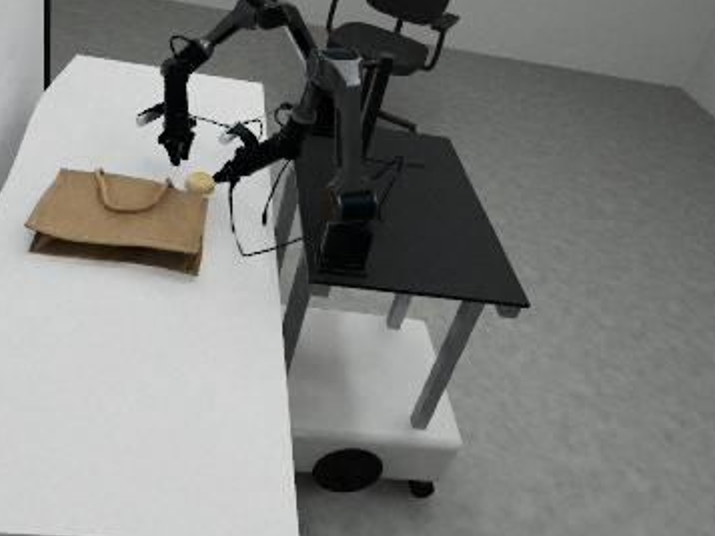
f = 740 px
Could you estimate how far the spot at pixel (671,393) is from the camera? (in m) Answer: 2.90 m
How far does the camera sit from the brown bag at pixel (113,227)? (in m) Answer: 1.55 m
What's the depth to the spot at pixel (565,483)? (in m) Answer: 2.40 m
